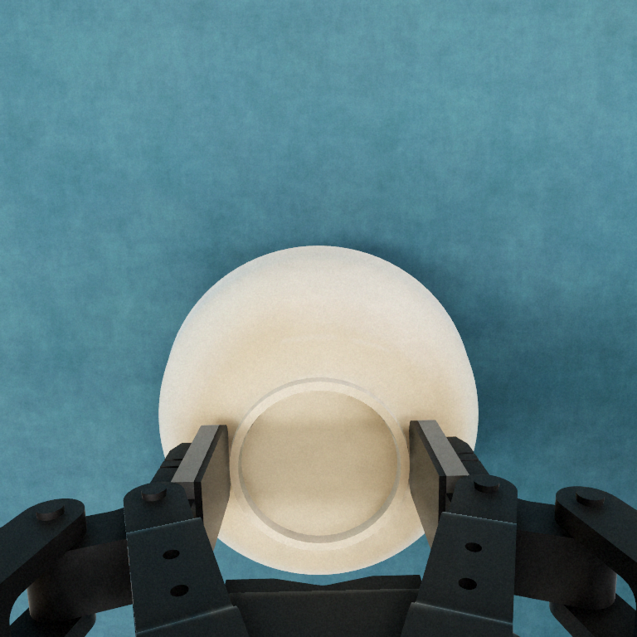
distance from the cream bowl at [273, 370] to the surface at [185, 505] (meters):
0.054
the surface at [336, 210] depth value (meters):
0.243
the cream bowl at [273, 370] range from camera (meters):
0.157
distant one of the surface at [595, 196], the surface at [322, 618]:
surface at [595, 196]
further back: the surface at [185, 505] or the surface at [381, 70]:
surface at [381, 70]
lens-to-surface at [98, 393] distance (meters):
0.255
